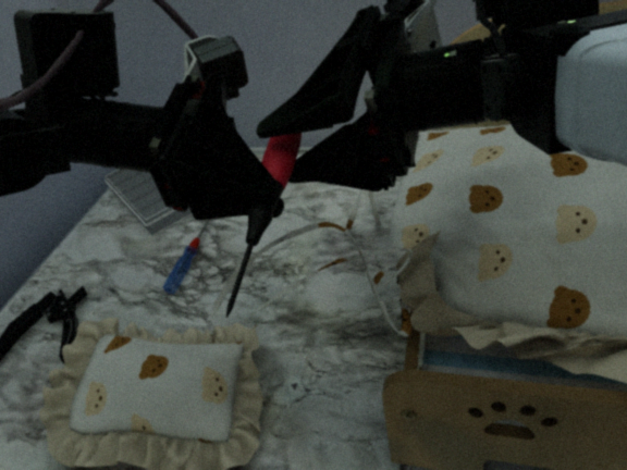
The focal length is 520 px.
the small white pillow near column 95, row 423 or the spot at pixel column 395, row 107 in front	spot at pixel column 395, row 107
nearer the camera, the spot at pixel column 545, row 44 or the spot at pixel column 128, row 461	spot at pixel column 545, row 44
the spot at pixel column 543, row 413 z-depth (centimetres)	41.8
camera proximity the spot at pixel column 432, row 222 vs the spot at pixel column 616, row 125	spot at pixel column 616, row 125
distance from camera to the spot at pixel column 81, row 56 (centimetres)	39.1
